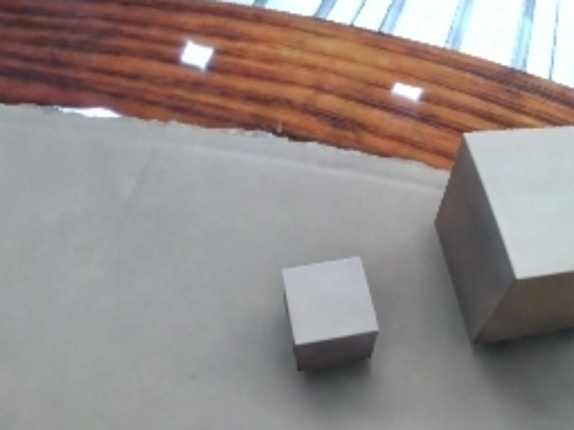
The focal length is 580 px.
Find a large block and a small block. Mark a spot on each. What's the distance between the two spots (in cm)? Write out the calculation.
Large block: at (545, 269), depth ≈ 16.9 cm
Small block: at (329, 291), depth ≈ 20.0 cm
Difference across the image ≈ 6.6 cm
Depth difference = 20.0 - 16.9 = 3.1 cm
Distance = sqrt(difference across the image^2 + depth difference^2) = sqrt(6.6^2 + 3.1^2) = 7.3 cm
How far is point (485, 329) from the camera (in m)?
0.205
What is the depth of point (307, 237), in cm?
24.2
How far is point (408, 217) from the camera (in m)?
0.247
